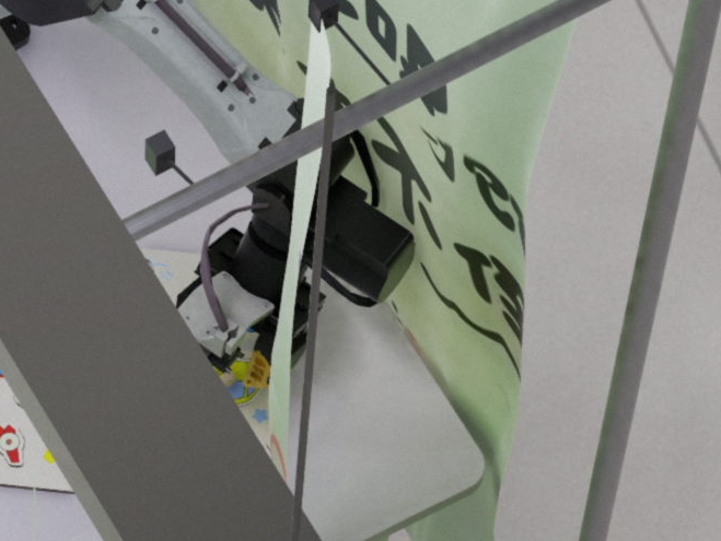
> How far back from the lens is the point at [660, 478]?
17.3 ft.
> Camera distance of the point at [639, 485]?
17.3 ft.
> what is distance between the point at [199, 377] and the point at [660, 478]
8.9 ft.
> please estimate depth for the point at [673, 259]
17.7 ft.
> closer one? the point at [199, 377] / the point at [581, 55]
The point at [199, 377].
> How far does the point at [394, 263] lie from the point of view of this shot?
14.1 ft.
